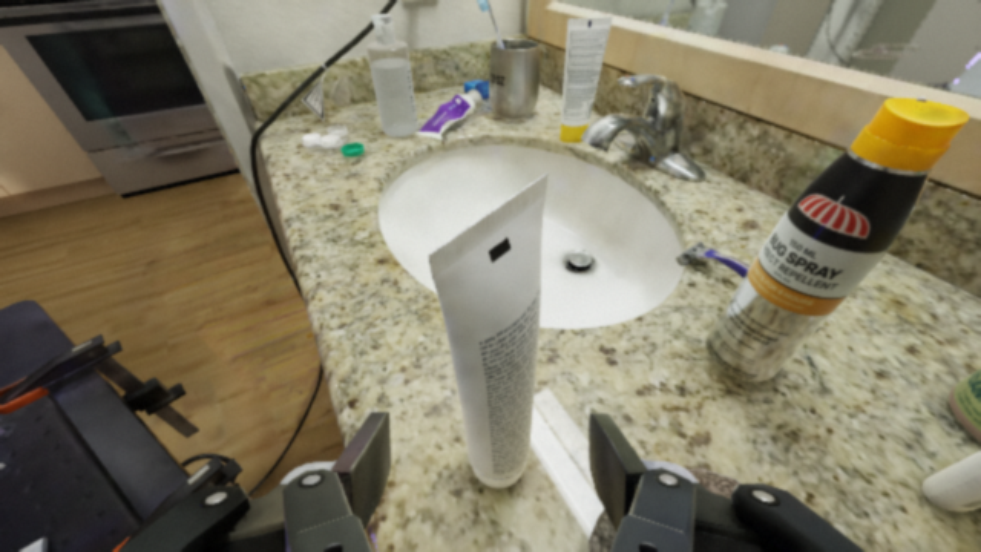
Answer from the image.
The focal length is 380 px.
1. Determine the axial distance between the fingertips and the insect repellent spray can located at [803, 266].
The approach-axis offset between the TCP and the insect repellent spray can located at [803, 266] is 8.4 centimeters.
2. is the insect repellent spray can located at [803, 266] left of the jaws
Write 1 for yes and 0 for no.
0
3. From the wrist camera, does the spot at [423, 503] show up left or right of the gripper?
Relative to the gripper, the spot at [423, 503] is on the left.
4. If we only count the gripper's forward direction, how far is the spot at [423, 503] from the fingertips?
The forward offset of the spot at [423, 503] from the gripper's fingertips along the gripper's axis is 8.4 centimeters.
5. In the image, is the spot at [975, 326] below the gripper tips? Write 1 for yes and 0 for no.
0.
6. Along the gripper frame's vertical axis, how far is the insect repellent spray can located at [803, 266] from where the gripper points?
For the arm to point straight at the insect repellent spray can located at [803, 266], its up/down shift in the end effector's frame is 5.7 centimeters up.
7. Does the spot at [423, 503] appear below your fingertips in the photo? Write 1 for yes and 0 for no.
1.
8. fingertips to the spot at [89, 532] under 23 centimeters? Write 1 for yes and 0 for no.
0
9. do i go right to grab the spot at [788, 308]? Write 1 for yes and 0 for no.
1
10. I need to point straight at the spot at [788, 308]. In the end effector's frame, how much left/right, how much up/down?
To line the gripper up with the spot at [788, 308] in its own frame, it should move 18.7 centimeters right and 3.0 centimeters up.
